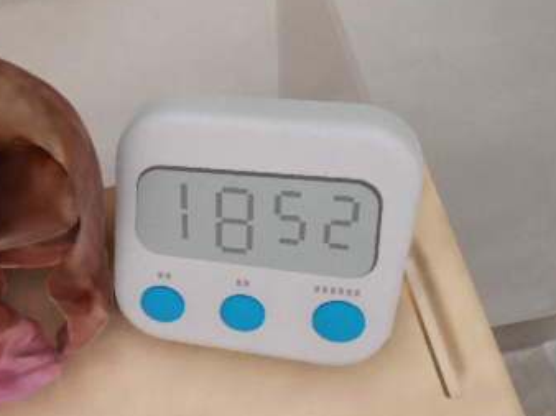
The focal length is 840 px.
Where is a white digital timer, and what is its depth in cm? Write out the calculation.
Pixel: (341, 186)
Edges: (115, 216), (411, 239)
Apparent span = √((411 − 115)² + (239 − 216)²) = 297 px
True span ≈ 5.9 cm
Distance = focal length × true span ÷ apparent span = 840 × 5.9 ÷ 297 = 16.7 cm
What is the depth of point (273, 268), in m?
0.17
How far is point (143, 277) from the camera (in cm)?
17.9
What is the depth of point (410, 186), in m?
0.15
